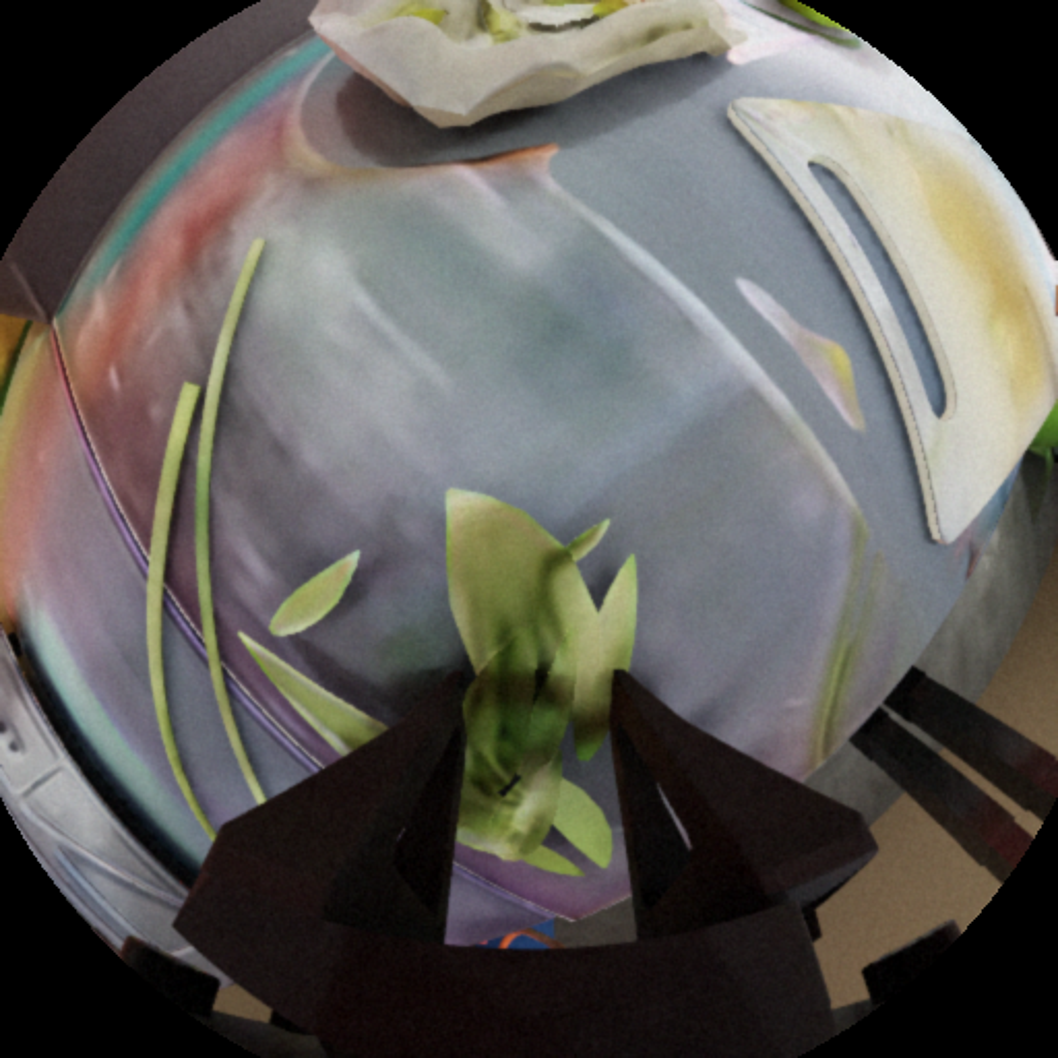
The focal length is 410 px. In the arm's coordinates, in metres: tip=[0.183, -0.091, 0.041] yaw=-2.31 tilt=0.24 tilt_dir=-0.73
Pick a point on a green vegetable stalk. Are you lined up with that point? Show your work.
Green vegetable stalk: pixel (203, 596)
Going straight down, the gripper lands at: (537, 659)
Gap right in the image ≈ -0.123 m
Gap up in the image ≈ 0.019 m
Image right, in the arm's axes = (cos(yaw), sin(yaw)) = (cos(-2.31), sin(-2.31)) = (-0.674, -0.739)
Image up, in the arm's axes = (-sin(yaw), cos(yaw)) = (0.739, -0.674)
Move = gap right * image right + gap up * image up = -0.123 * (-0.674, -0.739) + 0.019 * (0.739, -0.674) = (0.097, 0.078) m
New position = tip + move = (0.183, -0.091) + (0.097, 0.078) = (0.280, -0.013) m
Length of the move = sqrt(0.097^2 + 0.078^2) = 0.124 m
Lined up (within 0.02 m)? 0.124 >= 0.02, so no
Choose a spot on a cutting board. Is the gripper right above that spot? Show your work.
Cutting board: pixel (951, 455)
Going straight down, the gripper lands at: (537, 659)
Gap right in the image ≈ 0.175 m
Gap up in the image ≈ 0.070 m
Image right, in the arm's axes = (cos(yaw), sin(yaw)) = (cos(-2.31), sin(-2.31)) = (-0.674, -0.739)
Image up, in the arm's axes = (-sin(yaw), cos(yaw)) = (0.739, -0.674)
Move = gap right * image right + gap up * image up = 0.175 * (-0.674, -0.739) + 0.070 * (0.739, -0.674) = (-0.066, -0.177) m
New position = tip + move = (0.183, -0.091) + (-0.066, -0.177) = (0.117, -0.268) m
Length of the move = sqrt((-0.066)^2 + (-0.177)^2) = 0.189 m
Lined up (within 0.02 m)? 0.189 >= 0.02, so no
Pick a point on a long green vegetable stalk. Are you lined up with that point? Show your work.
Long green vegetable stalk: pixel (153, 585)
Going straight down, the gripper lands at: (537, 659)
Gap right in the image ≈ -0.155 m
Gap up in the image ≈ 0.021 m
Image right, in the arm's axes = (cos(yaw), sin(yaw)) = (cos(-2.31), sin(-2.31)) = (-0.674, -0.739)
Image up, in the arm's axes = (-sin(yaw), cos(yaw)) = (0.739, -0.674)
Move = gap right * image right + gap up * image up = -0.155 * (-0.674, -0.739) + 0.021 * (0.739, -0.674) = (0.120, 0.100) m
New position = tip + move = (0.183, -0.091) + (0.120, 0.100) = (0.303, 0.009) m
Length of the move = sqrt(0.120^2 + 0.100^2) = 0.156 m
Lined up (within 0.02 m)? 0.156 >= 0.02, so no
